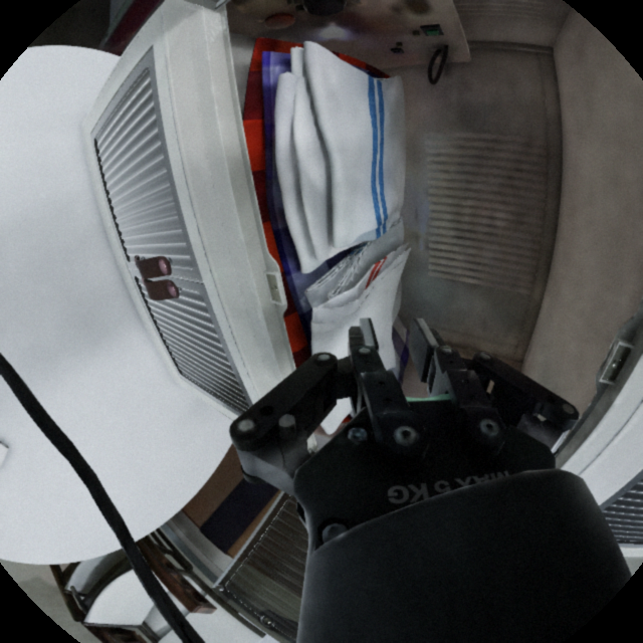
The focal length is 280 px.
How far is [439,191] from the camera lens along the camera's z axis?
0.317m

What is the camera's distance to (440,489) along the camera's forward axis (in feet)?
0.187

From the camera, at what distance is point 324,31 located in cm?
13.9

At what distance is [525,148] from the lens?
0.220 meters

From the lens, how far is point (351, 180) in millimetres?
161

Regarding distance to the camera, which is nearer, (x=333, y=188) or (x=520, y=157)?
(x=333, y=188)

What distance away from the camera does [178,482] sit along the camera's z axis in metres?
0.477

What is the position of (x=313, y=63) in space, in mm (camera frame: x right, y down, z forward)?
(-4, -136, 101)

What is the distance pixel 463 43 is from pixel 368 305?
0.942 feet

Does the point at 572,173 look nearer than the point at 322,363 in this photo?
No

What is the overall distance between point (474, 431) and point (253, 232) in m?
0.147

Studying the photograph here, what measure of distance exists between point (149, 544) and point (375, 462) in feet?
3.879

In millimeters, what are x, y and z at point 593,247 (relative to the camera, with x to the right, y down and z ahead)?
(214, -58, 137)

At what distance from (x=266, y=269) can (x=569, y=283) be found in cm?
28.1

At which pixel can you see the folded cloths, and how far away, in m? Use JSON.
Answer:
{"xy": [362, 103], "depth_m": 0.145}

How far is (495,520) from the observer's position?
0.027 m

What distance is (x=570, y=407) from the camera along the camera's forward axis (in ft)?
0.240

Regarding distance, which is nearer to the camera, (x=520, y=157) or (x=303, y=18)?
(x=303, y=18)
